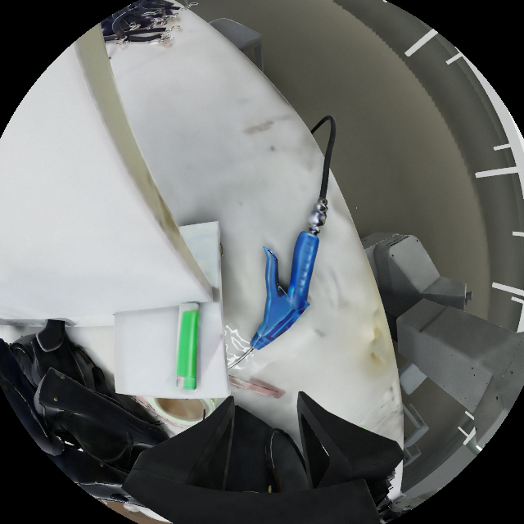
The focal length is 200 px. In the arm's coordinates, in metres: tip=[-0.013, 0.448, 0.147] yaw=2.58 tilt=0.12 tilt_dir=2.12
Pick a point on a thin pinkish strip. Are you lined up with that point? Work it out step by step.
Thin pinkish strip: at (251, 386)
Going straight down, the gripper lands at: (249, 306)
Error right in the image ≈ -0.001 m
Error up in the image ≈ -0.149 m
Image right, in the arm's axes = (cos(yaw), sin(yaw)) = (cos(2.58), sin(2.58)) = (-0.846, 0.533)
Image up, in the arm's axes = (-sin(yaw), cos(yaw)) = (-0.533, -0.846)
Move = error right × image right + error up × image up = -0.001 × (-0.846, 0.533) + (-0.149) × (-0.533, -0.846) = (0.080, 0.126) m
Target = tip + move = (-0.013, 0.448) + (0.080, 0.126) = (0.067, 0.574) m
Length of the move = √(0.080² + 0.126²) = 0.149 m
Lined up (within 0.02 m)? 0.149 ≥ 0.02, so no
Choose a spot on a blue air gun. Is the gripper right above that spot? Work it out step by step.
Blue air gun: at (283, 306)
Going straight down, the gripper lands at: (249, 306)
Error right in the image ≈ 0.044 m
Error up in the image ≈ 0.007 m
Image right, in the arm's axes = (cos(yaw), sin(yaw)) = (cos(2.58), sin(2.58)) = (-0.846, 0.533)
Image up, in the arm's axes = (-sin(yaw), cos(yaw)) = (-0.533, -0.846)
Move = error right × image right + error up × image up = 0.044 × (-0.846, 0.533) + 0.007 × (-0.533, -0.846) = (-0.041, 0.018) m
Target = tip + move = (-0.013, 0.448) + (-0.041, 0.018) = (-0.054, 0.466) m
Length of the move = √((-0.041)² + 0.018²) = 0.045 m
Lined up (within 0.02 m)? 0.045 ≥ 0.02, so no
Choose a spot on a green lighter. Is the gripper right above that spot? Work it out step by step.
Green lighter: at (190, 315)
Going straight down, the gripper lands at: (249, 306)
Error right in the image ≈ -0.063 m
Error up in the image ≈ 0.024 m, after correcting for the viewing angle (in raw pixels, the point is below the landing spot)
Image right, in the arm's axes = (cos(yaw), sin(yaw)) = (cos(2.58), sin(2.58)) = (-0.846, 0.533)
Image up, in the arm's axes = (-sin(yaw), cos(yaw)) = (-0.533, -0.846)
Move = error right × image right + error up × image up = -0.063 × (-0.846, 0.533) + 0.024 × (-0.533, -0.846) = (0.041, -0.054) m
Target = tip + move = (-0.013, 0.448) + (0.041, -0.054) = (0.028, 0.394) m
Length of the move = √(0.041² + (-0.054)²) = 0.068 m
Lined up (within 0.02 m)? 0.068 ≥ 0.02, so no
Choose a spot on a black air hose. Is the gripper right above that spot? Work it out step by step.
Black air hose: at (329, 151)
Going straight down, the gripper lands at: (249, 306)
Error right in the image ≈ 0.116 m
Error up in the image ≈ 0.228 m
Image right, in the arm's axes = (cos(yaw), sin(yaw)) = (cos(2.58), sin(2.58)) = (-0.846, 0.533)
Image up, in the arm's axes = (-sin(yaw), cos(yaw)) = (-0.533, -0.846)
Move = error right × image right + error up × image up = 0.116 × (-0.846, 0.533) + 0.228 × (-0.533, -0.846) = (-0.220, -0.131) m
Target = tip + move = (-0.013, 0.448) + (-0.220, -0.131) = (-0.233, 0.317) m
Length of the move = √((-0.220)² + (-0.131)²) = 0.256 m
Lined up (within 0.02 m)? 0.256 ≥ 0.02, so no
